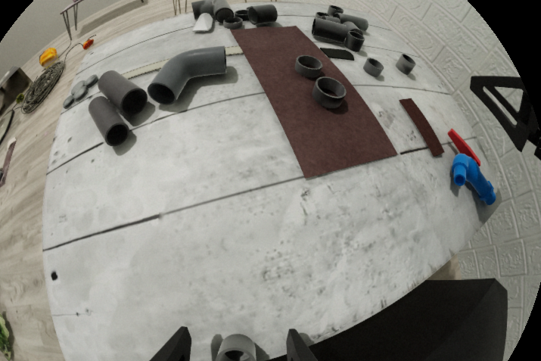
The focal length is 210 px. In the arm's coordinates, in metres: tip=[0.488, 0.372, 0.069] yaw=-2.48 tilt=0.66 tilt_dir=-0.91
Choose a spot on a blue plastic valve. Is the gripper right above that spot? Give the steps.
Blue plastic valve: at (465, 161)
Spot straight below the gripper: (240, 322)
Error right in the picture ~ 0.232 m
Error up in the picture ~ 0.121 m
Picture right, in the arm's axes = (cos(yaw), sin(yaw)) = (cos(-2.48), sin(-2.48)) = (-0.789, -0.614)
Picture up, in the arm's axes = (-sin(yaw), cos(yaw)) = (0.614, -0.789)
Move = error right * picture right + error up * picture up = 0.232 * (-0.789, -0.614) + 0.121 * (0.614, -0.789) = (-0.109, -0.238) m
Target = tip + move = (0.488, 0.372) + (-0.109, -0.238) = (0.379, 0.134) m
Length of the move = sqrt((-0.109)**2 + (-0.238)**2) = 0.262 m
Lined up (within 0.02 m)? 0.262 >= 0.02, so no
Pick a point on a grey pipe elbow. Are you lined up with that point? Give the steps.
Grey pipe elbow: at (159, 88)
Spot straight below the gripper: (240, 322)
Error right in the picture ~ -0.082 m
Error up in the picture ~ 0.192 m
Picture right, in the arm's axes = (cos(yaw), sin(yaw)) = (cos(-2.48), sin(-2.48)) = (-0.789, -0.614)
Picture up, in the arm's axes = (-sin(yaw), cos(yaw)) = (0.614, -0.789)
Move = error right * picture right + error up * picture up = -0.082 * (-0.789, -0.614) + 0.192 * (0.614, -0.789) = (0.183, -0.101) m
Target = tip + move = (0.488, 0.372) + (0.183, -0.101) = (0.671, 0.271) m
Length of the move = sqrt(0.183**2 + (-0.101)**2) = 0.209 m
Lined up (within 0.02 m)? 0.209 >= 0.02, so no
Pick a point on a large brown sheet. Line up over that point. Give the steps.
Large brown sheet: at (312, 144)
Spot straight below the gripper: (240, 322)
Error right in the picture ~ 0.055 m
Error up in the picture ~ 0.127 m
Picture right, in the arm's axes = (cos(yaw), sin(yaw)) = (cos(-2.48), sin(-2.48)) = (-0.789, -0.614)
Picture up, in the arm's axes = (-sin(yaw), cos(yaw)) = (0.614, -0.789)
Move = error right * picture right + error up * picture up = 0.055 * (-0.789, -0.614) + 0.127 * (0.614, -0.789) = (0.035, -0.134) m
Target = tip + move = (0.488, 0.372) + (0.035, -0.134) = (0.523, 0.238) m
Length of the move = sqrt(0.035**2 + (-0.134)**2) = 0.138 m
Already lined up (within 0.02 m)? 0.138 >= 0.02, so no
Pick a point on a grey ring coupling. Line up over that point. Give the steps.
Grey ring coupling: at (331, 104)
Spot straight below the gripper: (240, 322)
Error right in the picture ~ 0.077 m
Error up in the picture ~ 0.169 m
Picture right, in the arm's axes = (cos(yaw), sin(yaw)) = (cos(-2.48), sin(-2.48)) = (-0.789, -0.614)
Picture up, in the arm's axes = (-sin(yaw), cos(yaw)) = (0.614, -0.789)
Move = error right * picture right + error up * picture up = 0.077 * (-0.789, -0.614) + 0.169 * (0.614, -0.789) = (0.043, -0.181) m
Target = tip + move = (0.488, 0.372) + (0.043, -0.181) = (0.531, 0.191) m
Length of the move = sqrt(0.043**2 + (-0.181)**2) = 0.186 m
Already lined up (within 0.02 m)? 0.186 >= 0.02, so no
